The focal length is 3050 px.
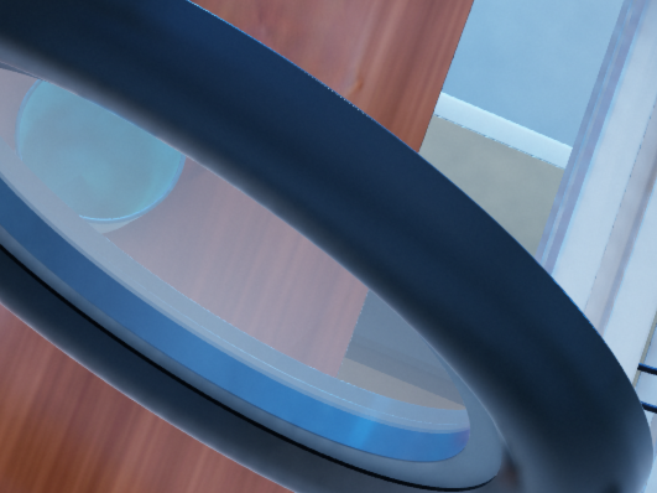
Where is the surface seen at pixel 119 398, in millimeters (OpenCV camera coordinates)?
(-68, 49, 995)

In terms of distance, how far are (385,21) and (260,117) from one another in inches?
15.26

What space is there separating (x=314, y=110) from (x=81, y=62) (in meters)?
0.054

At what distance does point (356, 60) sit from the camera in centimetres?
104.0

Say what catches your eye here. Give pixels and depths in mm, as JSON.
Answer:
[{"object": "round washing machine door", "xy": [272, 291], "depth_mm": 789}]

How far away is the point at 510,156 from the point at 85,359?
838mm

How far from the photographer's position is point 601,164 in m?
1.010

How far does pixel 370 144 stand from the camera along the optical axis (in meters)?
0.665

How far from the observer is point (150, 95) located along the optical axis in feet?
2.191

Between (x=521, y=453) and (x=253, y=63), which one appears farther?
(x=521, y=453)

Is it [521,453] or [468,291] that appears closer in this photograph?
[468,291]

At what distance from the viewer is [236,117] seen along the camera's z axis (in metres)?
0.663

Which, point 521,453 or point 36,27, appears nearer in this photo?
point 36,27

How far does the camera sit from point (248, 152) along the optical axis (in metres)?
0.665

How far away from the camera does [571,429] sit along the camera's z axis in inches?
27.91

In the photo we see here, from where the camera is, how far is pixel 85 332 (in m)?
0.871

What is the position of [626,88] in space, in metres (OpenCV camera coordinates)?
(0.100, -0.053, 1.018)
